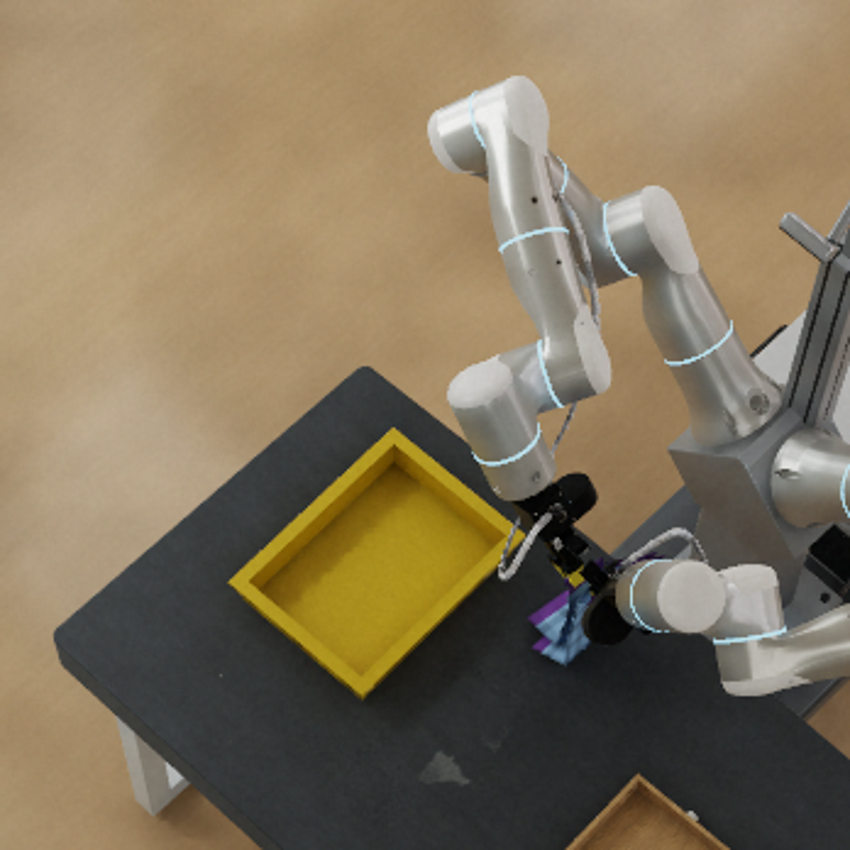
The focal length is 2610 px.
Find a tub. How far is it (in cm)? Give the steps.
Pixel: (382, 606)
Opposite edges: (294, 641), (457, 478)
Size in pixels = sqrt((457 - 294)^2 + (641 - 478)^2) = 231 px
True size: about 38.4 cm
Depth = focal length * true size / size in pixels = 2610 * 38.4 / 231 = 433.9 cm
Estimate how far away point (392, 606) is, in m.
4.143
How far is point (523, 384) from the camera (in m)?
3.681
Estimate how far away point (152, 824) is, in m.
4.795
